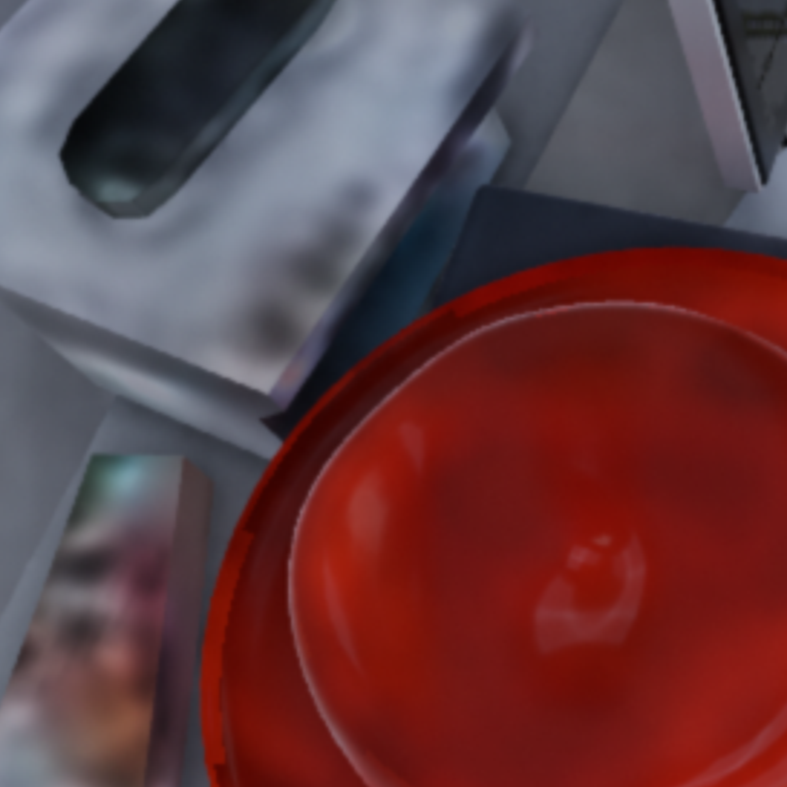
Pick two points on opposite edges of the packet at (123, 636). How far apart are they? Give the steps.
Real span ~ 5.7 cm
Endpoints: (29, 626), (195, 645)
Span in the image = sqrt((195 - 29)**2 + (645 - 626)**2) = 167 px
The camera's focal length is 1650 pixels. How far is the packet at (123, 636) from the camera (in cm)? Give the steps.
Distance from the camera = focal length * real span / span in the image = 1650 * 5.7 / 167 = 56.3 cm
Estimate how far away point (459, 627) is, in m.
0.424
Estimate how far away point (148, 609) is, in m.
0.558
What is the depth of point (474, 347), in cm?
45.5
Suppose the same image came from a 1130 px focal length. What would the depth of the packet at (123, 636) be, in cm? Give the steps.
Distance from the camera = focal length * real span / span in the image = 1130 * 5.7 / 167 = 38.6 cm
